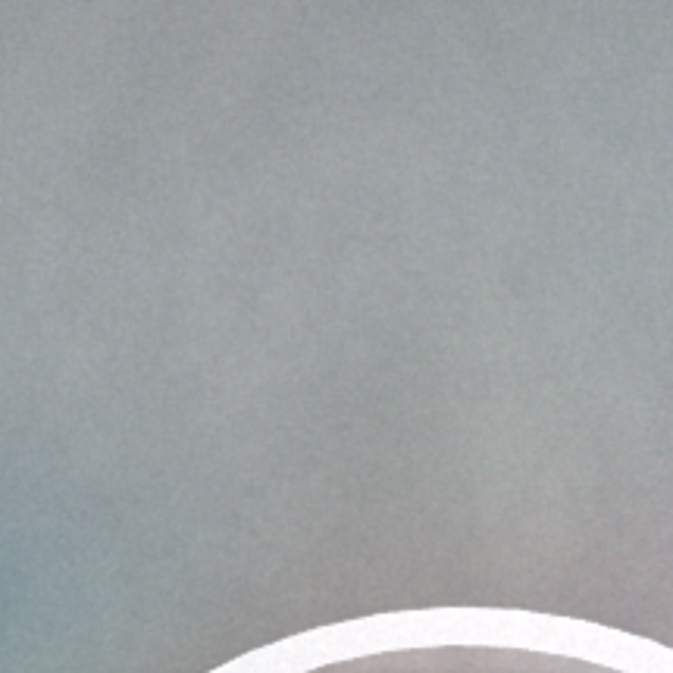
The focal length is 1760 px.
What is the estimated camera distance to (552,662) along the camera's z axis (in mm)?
86

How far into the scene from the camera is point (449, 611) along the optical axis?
0.282 ft

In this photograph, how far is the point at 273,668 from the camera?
0.09 meters

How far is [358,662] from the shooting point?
0.282ft

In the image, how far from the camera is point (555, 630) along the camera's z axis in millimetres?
85
